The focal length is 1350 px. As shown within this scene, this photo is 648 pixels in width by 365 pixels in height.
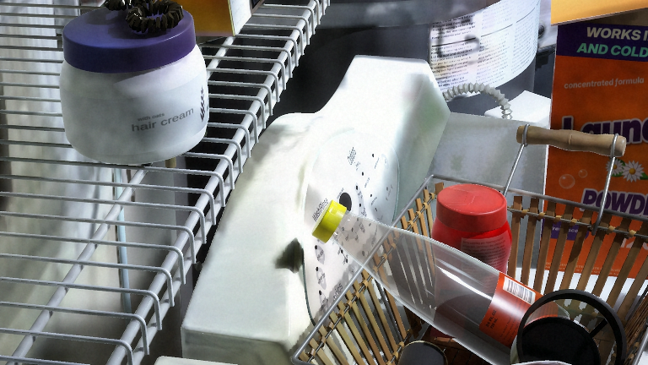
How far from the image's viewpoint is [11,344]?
1.436 m

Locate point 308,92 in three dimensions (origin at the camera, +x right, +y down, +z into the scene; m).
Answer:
(-0.022, -0.127, 1.914)

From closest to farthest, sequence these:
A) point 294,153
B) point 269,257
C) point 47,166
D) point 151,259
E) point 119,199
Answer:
1. point 119,199
2. point 269,257
3. point 294,153
4. point 47,166
5. point 151,259

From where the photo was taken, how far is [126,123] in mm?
885

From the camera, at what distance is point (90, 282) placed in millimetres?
1685

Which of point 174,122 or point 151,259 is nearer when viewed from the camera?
point 174,122

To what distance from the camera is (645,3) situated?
4.074ft

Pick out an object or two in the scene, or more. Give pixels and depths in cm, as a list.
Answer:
- white jar (102, 119): 88.6 cm
- wicker basket (572, 138): 128.4 cm
- yellow capped bottle (472, 319): 114.5 cm

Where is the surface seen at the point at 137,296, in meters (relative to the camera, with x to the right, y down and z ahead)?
(-0.262, 0.161, 1.898)

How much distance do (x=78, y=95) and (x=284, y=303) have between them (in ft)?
1.096

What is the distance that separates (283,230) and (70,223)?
47.5 centimetres

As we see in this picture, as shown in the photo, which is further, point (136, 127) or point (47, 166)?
point (47, 166)

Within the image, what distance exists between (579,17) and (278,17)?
28.8cm

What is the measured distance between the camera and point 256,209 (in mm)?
1219

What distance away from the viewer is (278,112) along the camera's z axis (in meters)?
1.971

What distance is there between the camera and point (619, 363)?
109.6 cm

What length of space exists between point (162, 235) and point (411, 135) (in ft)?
1.888

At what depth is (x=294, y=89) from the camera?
1.928 m
